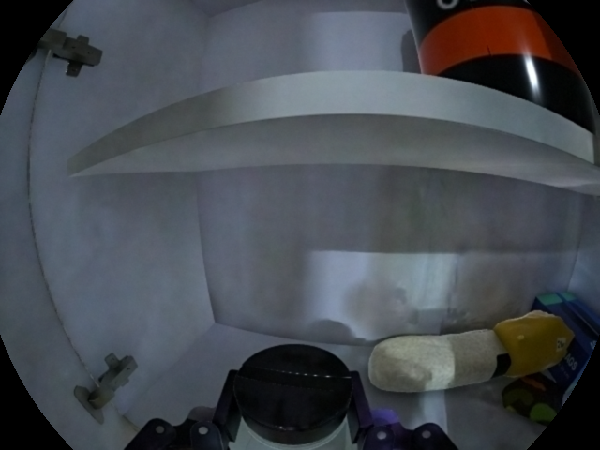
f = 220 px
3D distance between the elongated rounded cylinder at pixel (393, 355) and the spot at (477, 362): 12.8 cm.
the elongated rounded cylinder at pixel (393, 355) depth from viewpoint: 24.4 cm.
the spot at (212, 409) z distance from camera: 7.0 cm.
